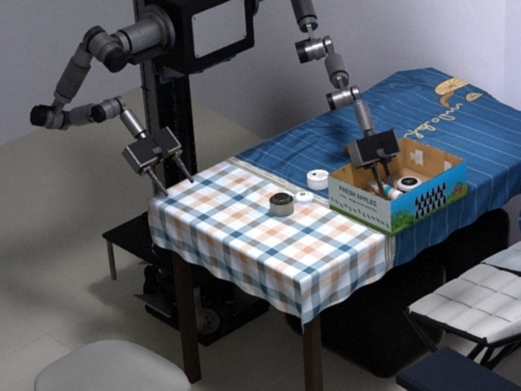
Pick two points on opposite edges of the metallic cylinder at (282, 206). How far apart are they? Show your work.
Physical size ≈ 7.2 cm
Edge pixels: (269, 206), (293, 206)
Size in the image = 293 − 269 = 24 px
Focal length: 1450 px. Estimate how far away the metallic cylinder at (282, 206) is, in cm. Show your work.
Depth = focal length × physical size / size in the image = 1450 × 7.2 / 24 = 435.0 cm
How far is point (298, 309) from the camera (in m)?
4.087
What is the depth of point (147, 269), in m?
5.082
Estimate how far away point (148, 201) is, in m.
4.488
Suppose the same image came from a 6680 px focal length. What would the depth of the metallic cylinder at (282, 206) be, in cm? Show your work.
Depth = focal length × physical size / size in the image = 6680 × 7.2 / 24 = 2004.0 cm
